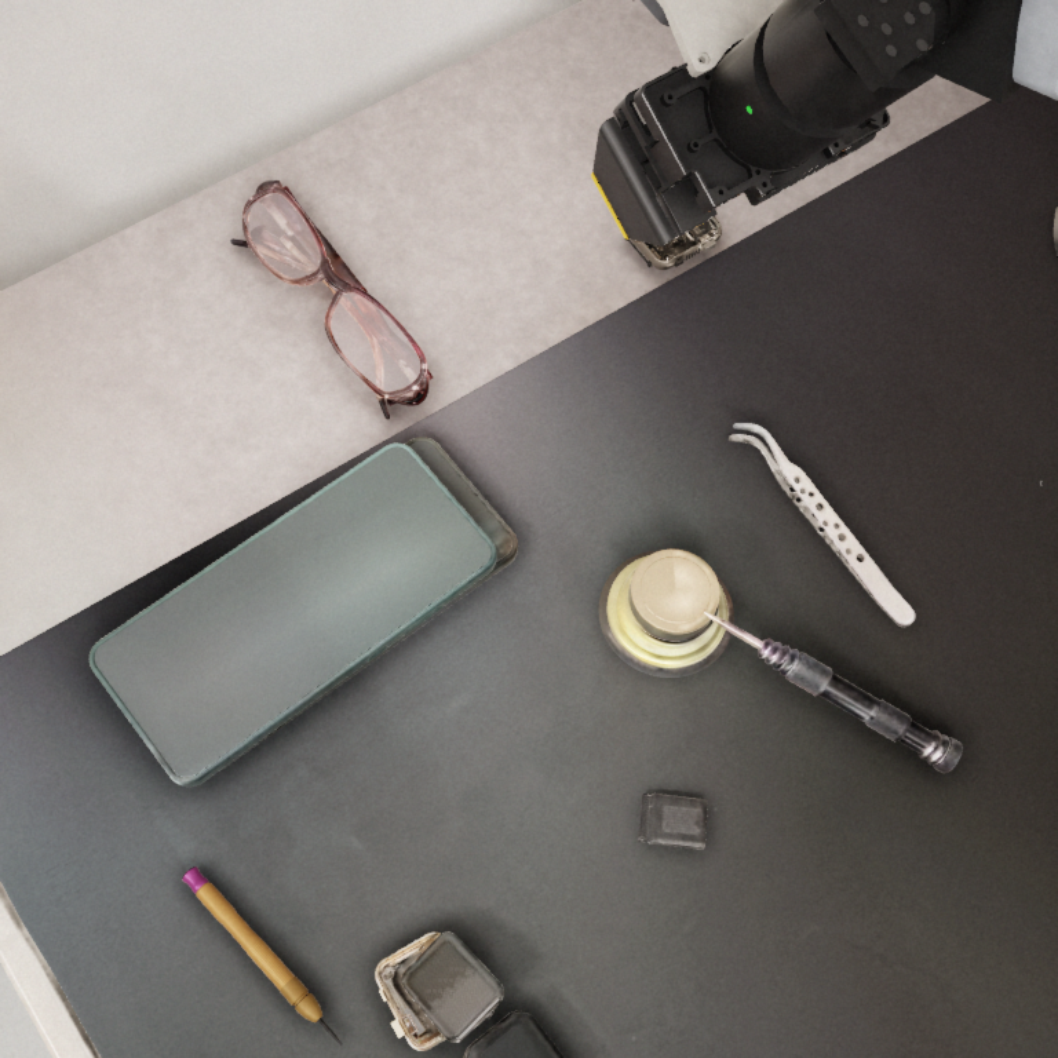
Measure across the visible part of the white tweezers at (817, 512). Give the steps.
Physical size ~ 12.5 cm
Opposite edges: (736, 423), (914, 620)
Apparent size = sqrt((914 - 736)**2 + (620 - 423)**2) = 266 px
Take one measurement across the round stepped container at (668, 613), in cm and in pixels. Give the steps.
Physical size ~ 6.3 cm
Opposite edges: (599, 613), (734, 613)
Apparent size = 734 - 599 = 135 px
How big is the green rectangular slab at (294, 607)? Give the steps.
Physical size ~ 17.5 cm
Opposite edges: (132, 725), (451, 493)
Apparent size = sqrt((451 - 132)**2 + (725 - 493)**2) = 394 px
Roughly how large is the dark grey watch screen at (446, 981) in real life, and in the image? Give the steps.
Physical size ~ 3.7 cm
Opposite edges: (421, 954), (483, 1021)
Apparent size = sqrt((483 - 421)**2 + (1021 - 954)**2) = 91 px
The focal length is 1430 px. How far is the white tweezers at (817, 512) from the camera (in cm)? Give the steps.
Depth = focal length * physical size / apparent size = 1430 * 12.5 / 266 = 67.2 cm
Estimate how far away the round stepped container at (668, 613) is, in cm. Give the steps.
Depth = focal length * physical size / apparent size = 1430 * 6.3 / 135 = 66.7 cm
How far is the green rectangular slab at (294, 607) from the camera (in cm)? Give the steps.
Depth = focal length * physical size / apparent size = 1430 * 17.5 / 394 = 63.5 cm
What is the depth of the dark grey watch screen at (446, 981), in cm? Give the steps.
Depth = focal length * physical size / apparent size = 1430 * 3.7 / 91 = 58.1 cm
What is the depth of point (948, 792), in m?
0.64
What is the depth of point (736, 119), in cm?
59.1
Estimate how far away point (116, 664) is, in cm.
62.0
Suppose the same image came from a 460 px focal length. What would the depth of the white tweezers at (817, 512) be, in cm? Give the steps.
Depth = focal length * physical size / apparent size = 460 * 12.5 / 266 = 21.6 cm
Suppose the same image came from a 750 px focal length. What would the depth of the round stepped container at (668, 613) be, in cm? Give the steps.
Depth = focal length * physical size / apparent size = 750 * 6.3 / 135 = 35.0 cm
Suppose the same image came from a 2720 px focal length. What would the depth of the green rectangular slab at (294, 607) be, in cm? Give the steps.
Depth = focal length * physical size / apparent size = 2720 * 17.5 / 394 = 120.8 cm
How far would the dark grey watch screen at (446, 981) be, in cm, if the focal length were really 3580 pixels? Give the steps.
Depth = focal length * physical size / apparent size = 3580 * 3.7 / 91 = 145.6 cm
